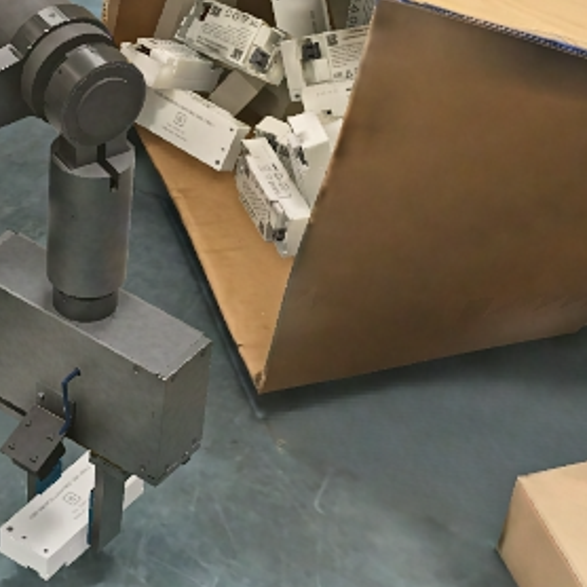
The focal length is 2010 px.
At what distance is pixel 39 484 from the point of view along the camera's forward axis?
47.20 inches

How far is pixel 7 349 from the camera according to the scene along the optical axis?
112.8 centimetres

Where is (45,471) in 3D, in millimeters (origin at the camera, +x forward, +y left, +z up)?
(1126, 140, -100)

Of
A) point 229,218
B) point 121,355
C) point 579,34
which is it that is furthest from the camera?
point 229,218

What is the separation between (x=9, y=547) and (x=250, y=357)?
0.251 m

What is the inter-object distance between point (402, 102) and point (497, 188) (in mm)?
89

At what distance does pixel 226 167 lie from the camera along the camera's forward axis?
150.1 cm

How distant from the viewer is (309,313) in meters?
1.298

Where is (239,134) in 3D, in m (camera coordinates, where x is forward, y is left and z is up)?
(1.491, 0.040, 0.117)

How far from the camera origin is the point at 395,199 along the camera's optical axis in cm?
124.0

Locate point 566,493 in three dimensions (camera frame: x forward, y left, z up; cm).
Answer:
(123.6, -16.9, -12.3)

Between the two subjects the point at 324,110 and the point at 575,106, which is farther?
the point at 324,110

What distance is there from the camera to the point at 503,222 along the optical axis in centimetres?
126.0

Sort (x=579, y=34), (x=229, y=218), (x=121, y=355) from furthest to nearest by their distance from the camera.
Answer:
(x=229, y=218) > (x=579, y=34) > (x=121, y=355)

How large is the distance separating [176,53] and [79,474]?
1.332ft

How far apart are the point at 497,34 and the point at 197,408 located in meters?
0.271

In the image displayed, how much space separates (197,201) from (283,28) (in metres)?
0.146

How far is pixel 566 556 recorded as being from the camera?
1.197m

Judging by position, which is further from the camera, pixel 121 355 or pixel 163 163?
pixel 163 163

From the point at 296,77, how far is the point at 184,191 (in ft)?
0.386

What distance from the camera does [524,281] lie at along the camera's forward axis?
4.339ft

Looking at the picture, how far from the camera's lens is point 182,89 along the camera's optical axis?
4.979 feet
